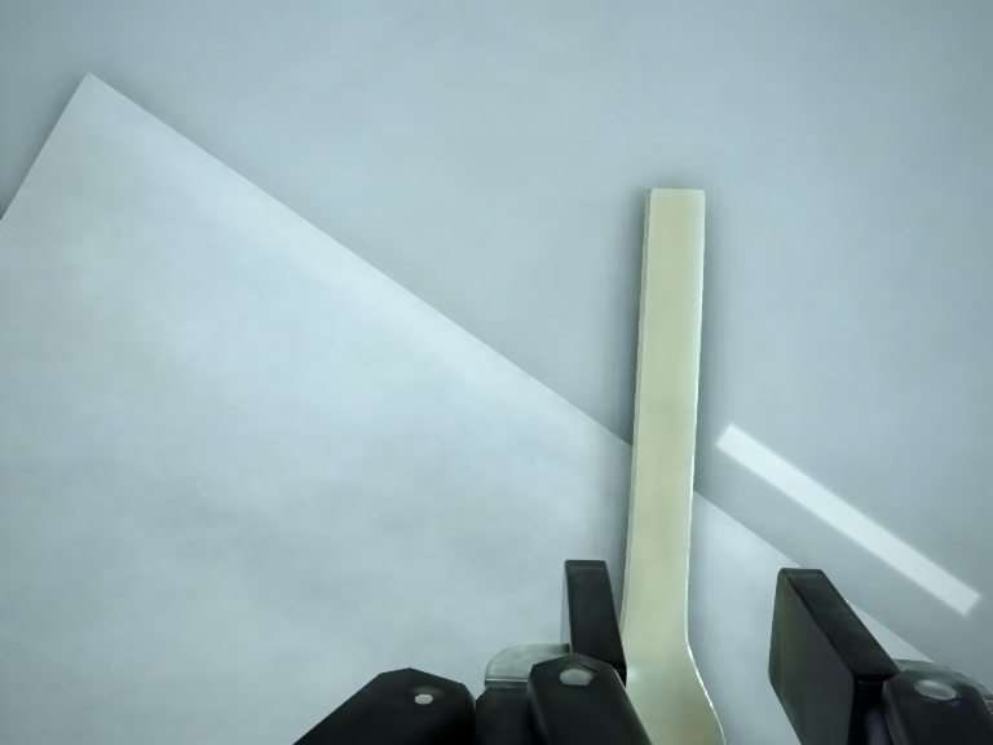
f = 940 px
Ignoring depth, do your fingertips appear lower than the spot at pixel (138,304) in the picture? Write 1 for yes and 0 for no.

1.

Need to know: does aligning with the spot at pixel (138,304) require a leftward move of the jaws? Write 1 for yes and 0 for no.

1

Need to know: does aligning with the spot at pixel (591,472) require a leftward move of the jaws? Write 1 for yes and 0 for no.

1

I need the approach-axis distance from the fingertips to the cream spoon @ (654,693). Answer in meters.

Around 0.034 meters forward.

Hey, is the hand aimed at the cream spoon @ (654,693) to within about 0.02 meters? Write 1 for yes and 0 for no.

0

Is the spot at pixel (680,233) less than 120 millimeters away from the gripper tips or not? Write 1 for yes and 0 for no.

1

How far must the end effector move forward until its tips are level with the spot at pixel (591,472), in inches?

I'd say 1.5 inches.

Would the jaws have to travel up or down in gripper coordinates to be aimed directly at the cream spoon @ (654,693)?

It's down in the gripper's frame.

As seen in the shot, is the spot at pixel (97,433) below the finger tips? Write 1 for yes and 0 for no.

0.

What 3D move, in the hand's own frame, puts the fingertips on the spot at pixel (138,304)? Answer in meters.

The gripper should go 0.108 meters left, 0.049 meters up and 0.039 meters forward.

